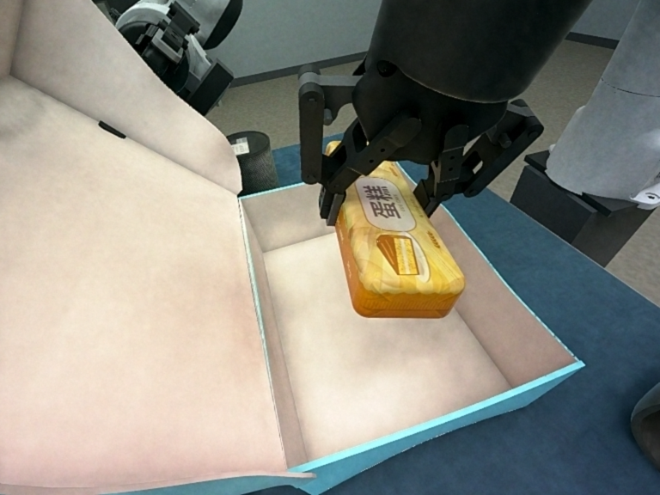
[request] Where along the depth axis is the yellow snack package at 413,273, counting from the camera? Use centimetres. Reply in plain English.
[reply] From the viewpoint of this photo, the yellow snack package at 413,273 is 16.2 cm away.
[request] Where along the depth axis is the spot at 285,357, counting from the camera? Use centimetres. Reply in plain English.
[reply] From the viewpoint of this photo, the spot at 285,357 is 32.0 cm away.
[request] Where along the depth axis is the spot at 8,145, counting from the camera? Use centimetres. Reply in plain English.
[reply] From the viewpoint of this photo, the spot at 8,145 is 19.2 cm away.
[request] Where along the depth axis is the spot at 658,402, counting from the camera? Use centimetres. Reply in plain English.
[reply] From the viewpoint of this photo, the spot at 658,402 is 21.4 cm away.
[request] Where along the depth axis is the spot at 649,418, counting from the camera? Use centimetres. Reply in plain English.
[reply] From the viewpoint of this photo, the spot at 649,418 is 25.0 cm away.
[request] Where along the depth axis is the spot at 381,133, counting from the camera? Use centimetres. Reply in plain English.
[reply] From the viewpoint of this photo, the spot at 381,133 is 16.0 cm away.
